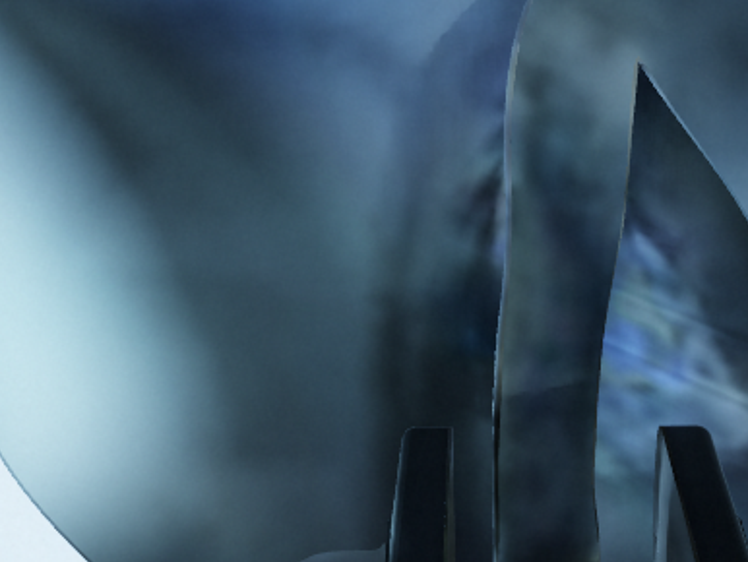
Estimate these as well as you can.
Query: So how far away from us is pixel (467, 365) in this picture, in mm?
Result: From the viewpoint of this photo, pixel (467, 365) is 214 mm away.
Query: So how far away from us is pixel (361, 115) in this picture, in mm?
Result: From the viewpoint of this photo, pixel (361, 115) is 191 mm away.
Query: alignment move for pixel (361, 115), in mm?
Result: Lining up the fingers on pixel (361, 115) means moving them 28 mm left and 45 mm up.
Query: Pixel (467, 365) — how much sideways and how much up or down to line up, in mm?
Result: The alignment correction needed for pixel (467, 365) in the tool frame is 12 mm left and 0 mm up.
